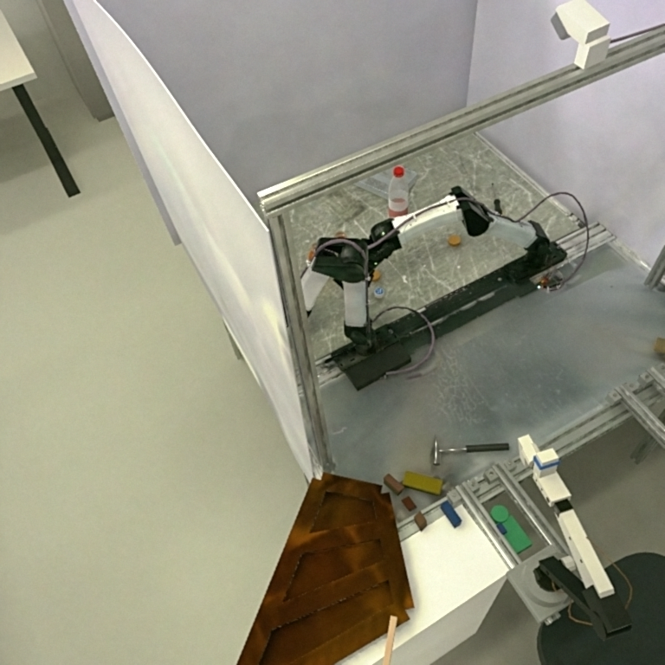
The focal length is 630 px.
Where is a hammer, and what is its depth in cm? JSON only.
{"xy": [474, 448], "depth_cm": 164.1}
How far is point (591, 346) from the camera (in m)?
1.81
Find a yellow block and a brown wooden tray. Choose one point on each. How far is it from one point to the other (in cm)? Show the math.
Yellow block: at (432, 487), depth ≈ 158.4 cm
Brown wooden tray: at (325, 588), depth ≈ 145.6 cm
Difference in the image plane ≈ 33.4 cm
Depth difference = 158.4 − 145.6 = 12.8 cm
Distance = √(difference in the image plane² + depth difference²) = √(33.4² + 12.8²) = 35.8 cm
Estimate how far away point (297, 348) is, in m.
1.20
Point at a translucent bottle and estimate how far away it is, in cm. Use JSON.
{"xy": [397, 192], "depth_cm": 199.5}
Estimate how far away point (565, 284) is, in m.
1.94
